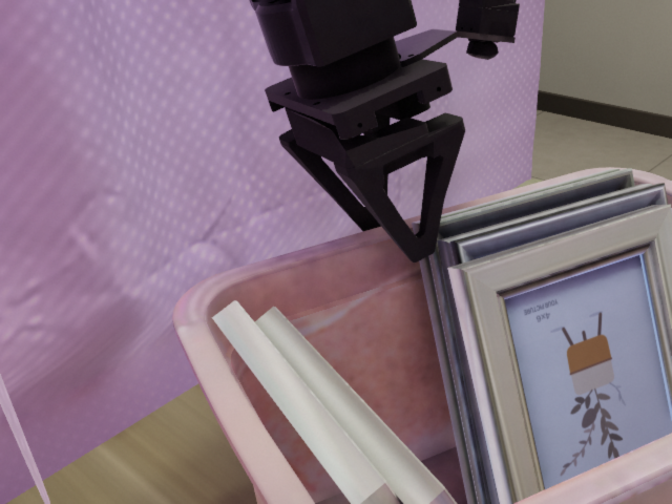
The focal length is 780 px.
Can you tell me whether pixel (541, 499) or pixel (397, 93) is closer to the camera? Answer in a sentence.
Answer:
Pretty sure it's pixel (541, 499).
Pixel (270, 353) and pixel (489, 441): which is further from the camera? Answer in a sentence.
Answer:
That would be pixel (489, 441).
How far does pixel (397, 93) sit from pixel (270, 353)? Tell me briefly.
Answer:
Just about 13.5 cm.
Pixel (525, 500) — depth? Tell me briefly.
Answer:
Close to 28.0 cm.
Give the depth of pixel (356, 397) relative to the camera. Tell me briefly.
Answer:
About 32.5 cm.
Could you work out the distance between pixel (258, 324) and pixel (489, 441)? Tell me briefly.
Answer:
About 14.5 cm, straight-line.
If I'm looking through this camera, how far away is pixel (258, 324)? Tell me briefly.
Answer:
Close to 38.5 cm.
